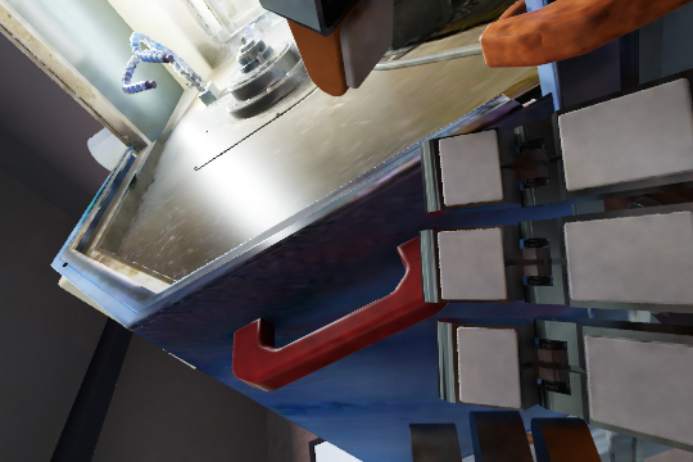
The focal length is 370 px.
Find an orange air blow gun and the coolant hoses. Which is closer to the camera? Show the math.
Orange air blow gun: pixel (589, 22), depth ≈ 16.7 cm
Coolant hoses: pixel (208, 95), depth ≈ 86.9 cm
Depths: 16.7 < 86.9
Closer to the camera: orange air blow gun
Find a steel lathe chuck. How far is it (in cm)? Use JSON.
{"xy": [277, 73], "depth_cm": 61.4}
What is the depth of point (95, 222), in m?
0.626
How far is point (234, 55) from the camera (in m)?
1.183
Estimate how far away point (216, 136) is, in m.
0.668
